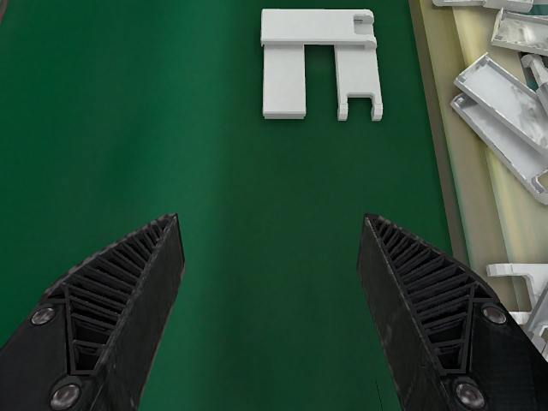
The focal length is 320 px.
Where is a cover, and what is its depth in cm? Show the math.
Pixel: (278, 28)
Edge pixels: (261, 26), (354, 29)
Size in the image = √((354 - 261)² + (29 - 26)²) = 93 px
Real size ≈ 8.5 cm
Depth = focal length × real size / size in the image = 320 × 8.5 / 93 = 29.2 cm
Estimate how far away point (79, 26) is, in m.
0.325
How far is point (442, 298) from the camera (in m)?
0.082
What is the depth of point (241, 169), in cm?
27.3
